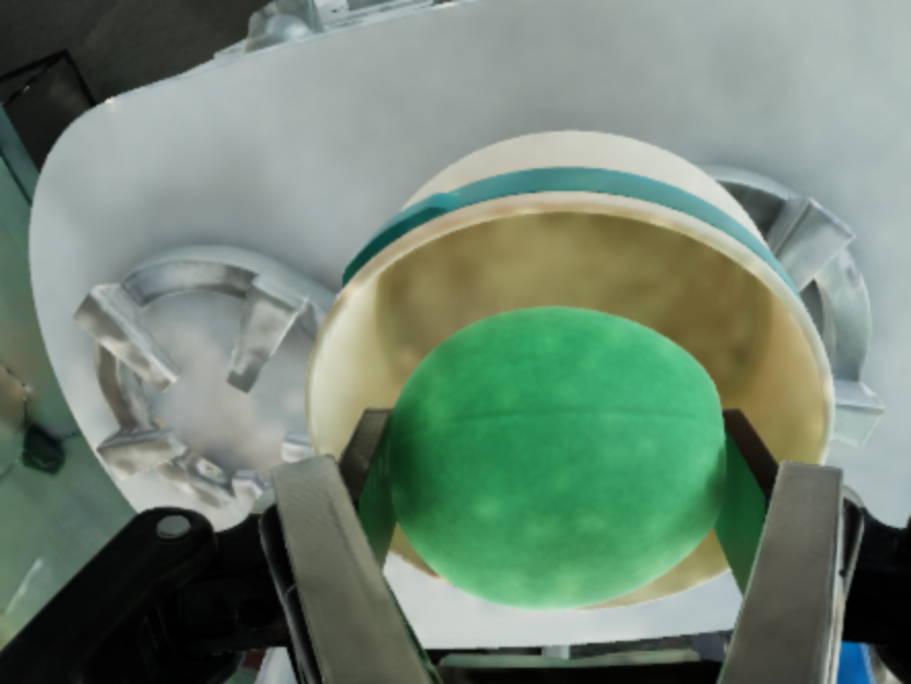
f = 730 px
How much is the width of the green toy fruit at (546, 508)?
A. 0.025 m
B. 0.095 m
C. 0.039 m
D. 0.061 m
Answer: D
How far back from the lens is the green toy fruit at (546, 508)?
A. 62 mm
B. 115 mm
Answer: B
